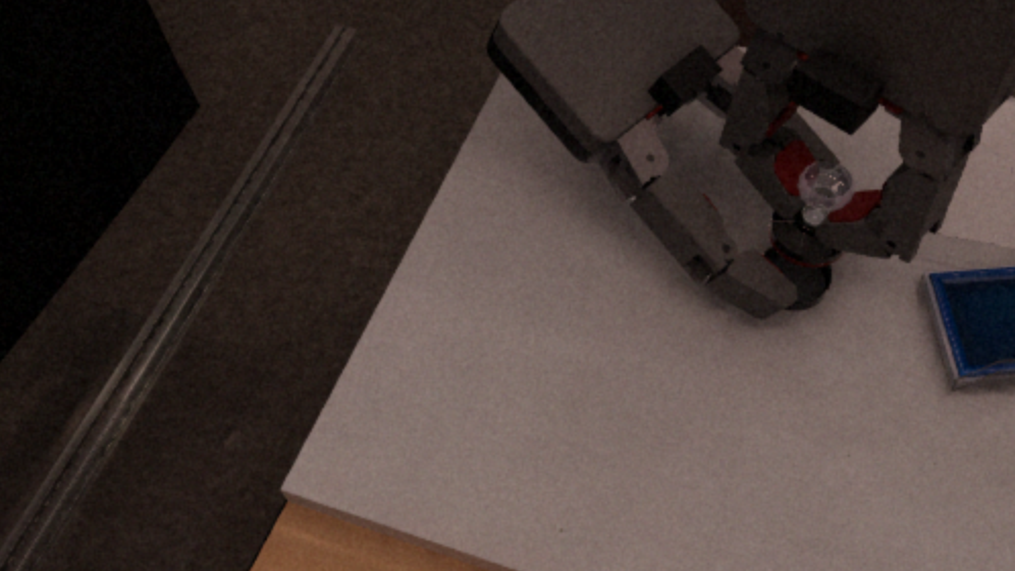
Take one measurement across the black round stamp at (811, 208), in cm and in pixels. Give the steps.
True size ~ 7.1 cm
Edge pixels: (803, 266), (818, 161)
Size in the image = sqrt((818 - 803)**2 + (266 - 161)**2) = 106 px
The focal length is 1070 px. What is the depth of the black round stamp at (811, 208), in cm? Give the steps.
Distance = focal length * true size / size in the image = 1070 * 7.1 / 106 = 71.7 cm
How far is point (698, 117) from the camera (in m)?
0.857
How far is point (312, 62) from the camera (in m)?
1.770
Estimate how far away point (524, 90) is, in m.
0.720
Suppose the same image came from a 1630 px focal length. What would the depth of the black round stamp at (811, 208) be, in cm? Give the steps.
Distance = focal length * true size / size in the image = 1630 * 7.1 / 106 = 109.2 cm
